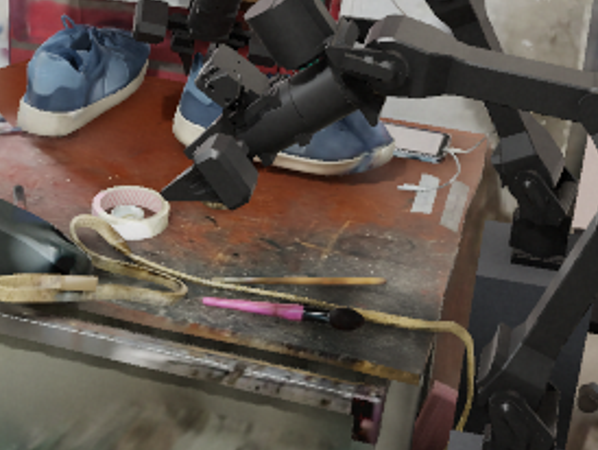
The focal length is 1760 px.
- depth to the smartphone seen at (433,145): 7.8 feet
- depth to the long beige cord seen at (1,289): 6.5 feet
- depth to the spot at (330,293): 6.8 feet
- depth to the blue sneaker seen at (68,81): 7.5 feet
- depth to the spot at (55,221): 7.0 feet
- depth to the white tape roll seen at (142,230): 7.0 feet
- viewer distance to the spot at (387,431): 7.1 feet
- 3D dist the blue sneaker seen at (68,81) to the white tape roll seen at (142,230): 0.9 feet
